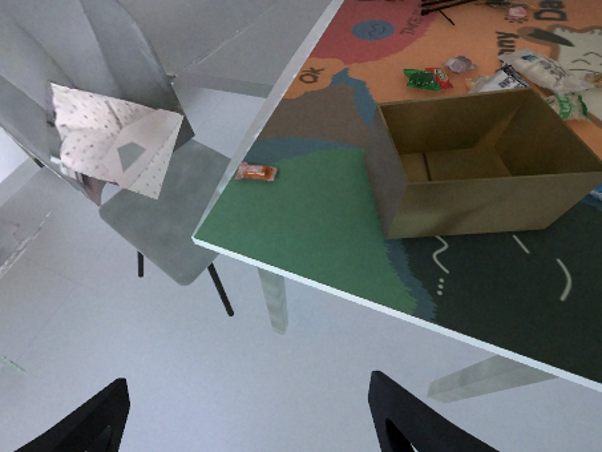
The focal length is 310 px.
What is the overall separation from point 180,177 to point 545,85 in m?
0.871

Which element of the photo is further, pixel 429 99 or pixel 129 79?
pixel 129 79

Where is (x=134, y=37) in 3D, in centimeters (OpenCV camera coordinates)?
(-45.2, -51.2, 78.3)

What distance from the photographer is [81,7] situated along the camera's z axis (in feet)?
2.253

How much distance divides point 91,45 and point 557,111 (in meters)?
0.987

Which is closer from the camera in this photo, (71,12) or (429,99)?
(429,99)

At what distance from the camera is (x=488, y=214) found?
399 mm

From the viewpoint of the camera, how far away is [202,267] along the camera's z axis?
2.667 feet

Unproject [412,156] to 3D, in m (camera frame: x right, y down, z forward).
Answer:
(0.162, -0.106, 0.502)

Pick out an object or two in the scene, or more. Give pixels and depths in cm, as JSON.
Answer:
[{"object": "long whitish snack pack", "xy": [534, 64], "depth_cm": 59.0}, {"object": "brown cardboard box", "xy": [475, 190], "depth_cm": 36.0}]

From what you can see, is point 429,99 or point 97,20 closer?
point 429,99

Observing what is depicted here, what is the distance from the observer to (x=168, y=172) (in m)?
0.967

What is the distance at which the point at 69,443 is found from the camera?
0.071 meters

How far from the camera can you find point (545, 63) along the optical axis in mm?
586

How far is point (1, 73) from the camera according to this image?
1.920 ft

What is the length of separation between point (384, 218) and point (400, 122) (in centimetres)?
13.7

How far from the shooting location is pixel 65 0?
0.665 meters

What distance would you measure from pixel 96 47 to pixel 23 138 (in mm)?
320
